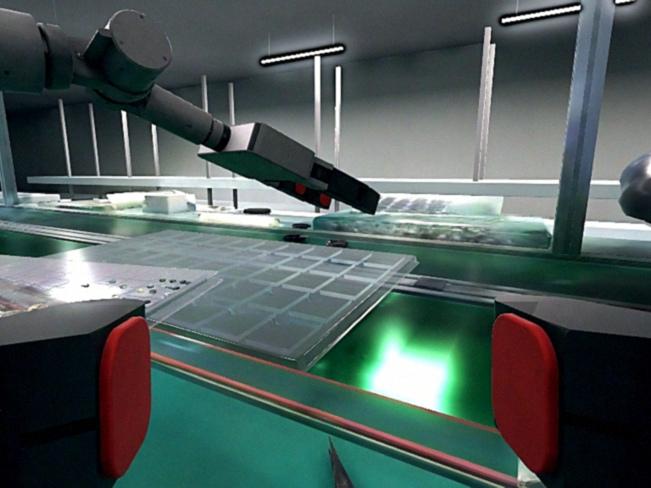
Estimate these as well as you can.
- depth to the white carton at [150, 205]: 130.0 centimetres.
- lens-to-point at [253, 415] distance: 24.1 centimetres.
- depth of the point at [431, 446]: 20.9 centimetres.
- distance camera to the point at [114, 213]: 122.8 centimetres.
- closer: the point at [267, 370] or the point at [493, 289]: The point at [267, 370].
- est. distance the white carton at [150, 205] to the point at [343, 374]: 120.8 centimetres.
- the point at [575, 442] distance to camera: 8.2 centimetres.
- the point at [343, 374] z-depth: 29.5 centimetres.
